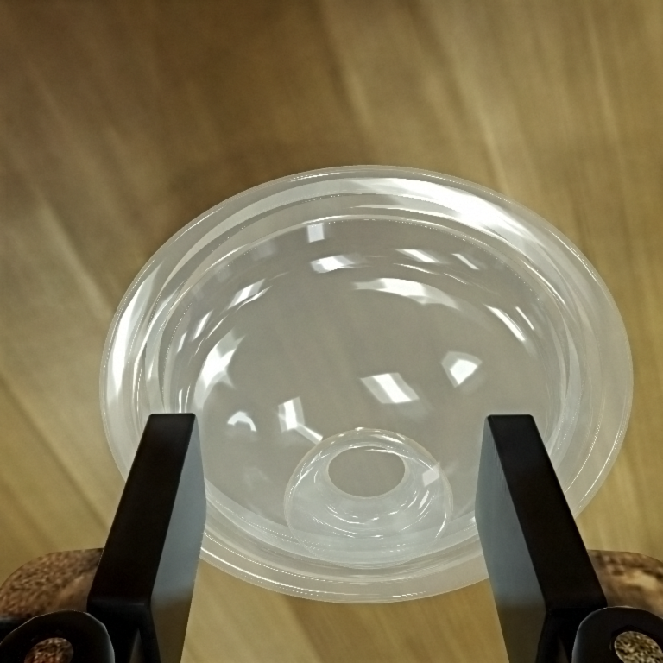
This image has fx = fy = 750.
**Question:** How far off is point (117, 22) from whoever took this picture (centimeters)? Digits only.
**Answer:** 11.1

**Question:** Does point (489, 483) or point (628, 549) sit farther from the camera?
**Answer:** point (628, 549)

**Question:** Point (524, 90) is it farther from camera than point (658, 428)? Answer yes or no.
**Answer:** No

